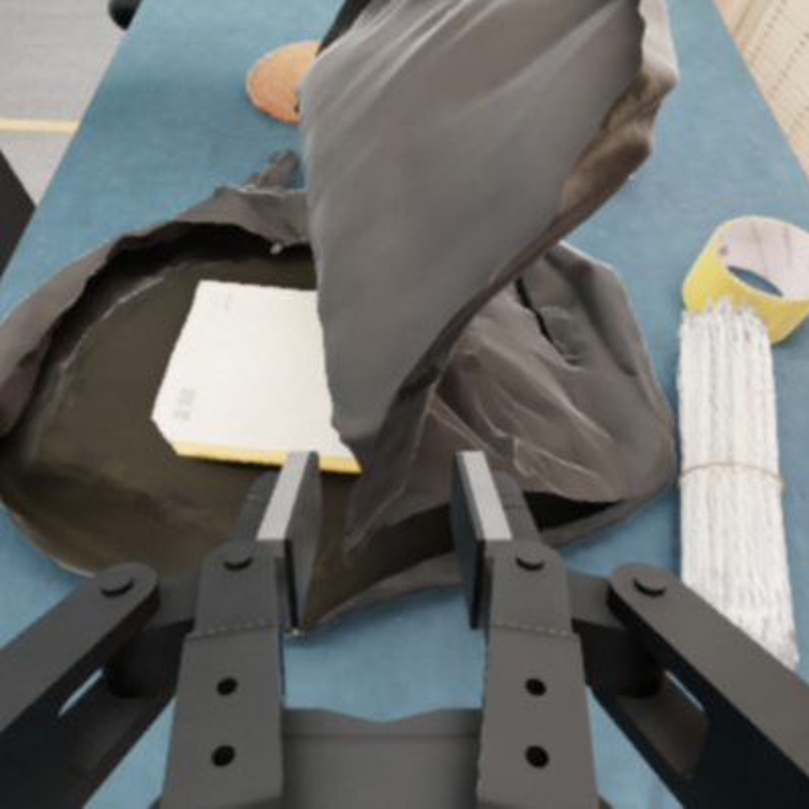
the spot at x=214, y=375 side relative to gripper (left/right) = Left.
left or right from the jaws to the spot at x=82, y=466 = Left.
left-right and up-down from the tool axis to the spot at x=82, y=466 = 18 centimetres left, 10 centimetres down.
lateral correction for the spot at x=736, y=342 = Right.
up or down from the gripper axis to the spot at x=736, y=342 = Down.
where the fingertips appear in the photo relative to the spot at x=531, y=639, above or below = Above.
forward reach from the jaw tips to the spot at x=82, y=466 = 18 centimetres.
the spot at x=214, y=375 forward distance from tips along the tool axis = 25 centimetres.
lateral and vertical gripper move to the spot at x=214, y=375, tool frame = 12 centimetres left, 7 centimetres down.
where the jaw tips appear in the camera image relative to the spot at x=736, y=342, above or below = Below.
